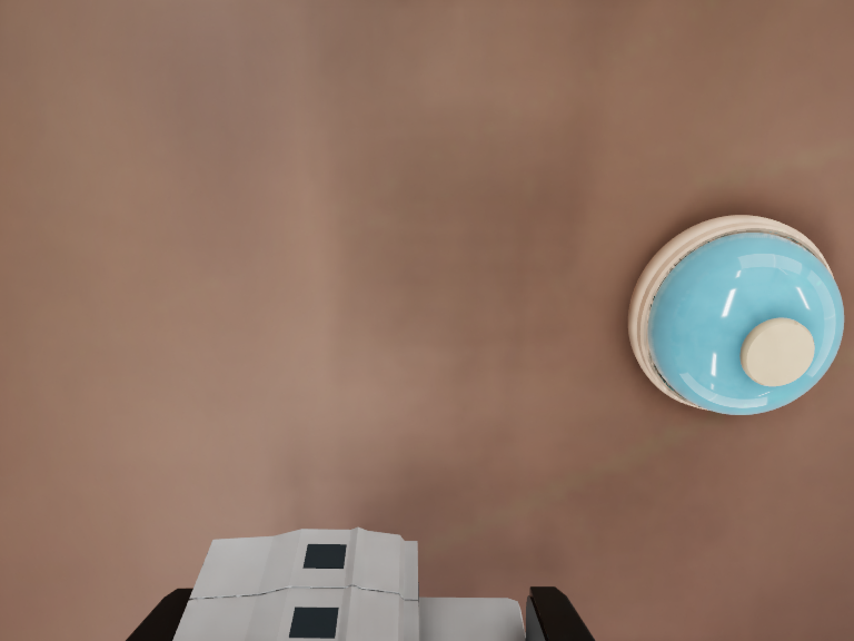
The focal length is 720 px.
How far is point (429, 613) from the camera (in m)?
0.16
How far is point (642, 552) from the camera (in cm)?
27.8
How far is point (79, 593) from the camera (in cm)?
27.7
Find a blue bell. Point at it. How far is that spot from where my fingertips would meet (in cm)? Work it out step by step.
Where the fingertips would meet: at (369, 623), depth ~ 15.6 cm
Blue bell: at (735, 338), depth ~ 21.3 cm
Ahead = object depth - fingertip depth = 21.3 - 15.6 = 5.7 cm
Right of the fingertips ~ 10.4 cm
Down from the fingertips ~ -6.0 cm
Straight-line distance = sqrt(ahead**2 + right**2 + down**2) = sqrt(5.7**2 + 10.4**2 + (-6.0)**2) = 13.3 cm
